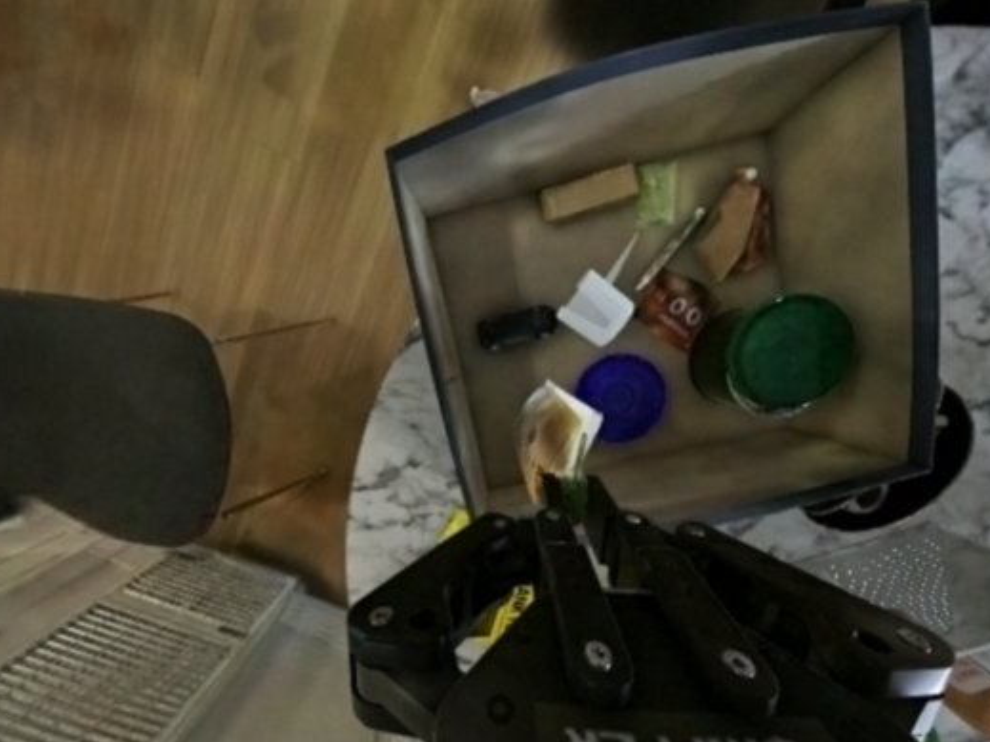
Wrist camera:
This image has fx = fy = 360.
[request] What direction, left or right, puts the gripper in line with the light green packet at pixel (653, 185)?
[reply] right
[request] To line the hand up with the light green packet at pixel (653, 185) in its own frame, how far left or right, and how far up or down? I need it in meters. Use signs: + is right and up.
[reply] [0.097, 0.192]
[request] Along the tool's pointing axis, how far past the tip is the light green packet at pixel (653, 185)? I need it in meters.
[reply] 0.190
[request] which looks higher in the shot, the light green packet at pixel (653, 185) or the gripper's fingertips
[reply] the light green packet at pixel (653, 185)
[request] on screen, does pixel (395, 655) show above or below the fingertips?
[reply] below
